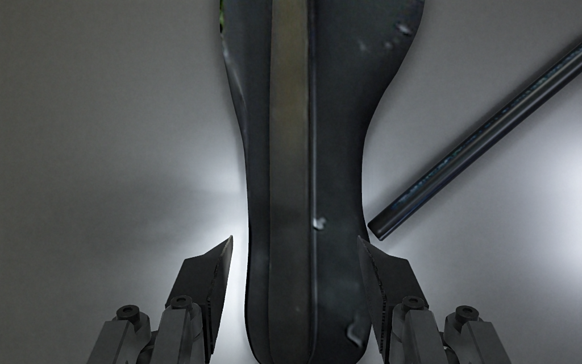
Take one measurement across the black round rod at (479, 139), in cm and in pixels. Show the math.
Physical size ≈ 1.0 cm
Edge pixels: (472, 132), (488, 150)
Size in the image = sqrt((488 - 472)^2 + (150 - 132)^2) = 24 px
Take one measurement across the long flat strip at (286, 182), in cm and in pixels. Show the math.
Physical size ≈ 1.8 cm
Edge pixels: (270, 182), (310, 182)
Size in the image = 310 - 270 = 40 px
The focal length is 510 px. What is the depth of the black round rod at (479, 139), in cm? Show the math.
Distance = focal length * physical size / size in the image = 510 * 1.0 / 24 = 21.2 cm
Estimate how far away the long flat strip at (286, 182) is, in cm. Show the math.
Distance = focal length * physical size / size in the image = 510 * 1.8 / 40 = 22.9 cm
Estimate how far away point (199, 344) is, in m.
0.133
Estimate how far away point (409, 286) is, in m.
0.147
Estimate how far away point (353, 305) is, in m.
0.232
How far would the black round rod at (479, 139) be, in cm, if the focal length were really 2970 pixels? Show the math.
Distance = focal length * physical size / size in the image = 2970 * 1.0 / 24 = 123.8 cm
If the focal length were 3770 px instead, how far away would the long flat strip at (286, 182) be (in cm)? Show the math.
Distance = focal length * physical size / size in the image = 3770 * 1.8 / 40 = 169.7 cm
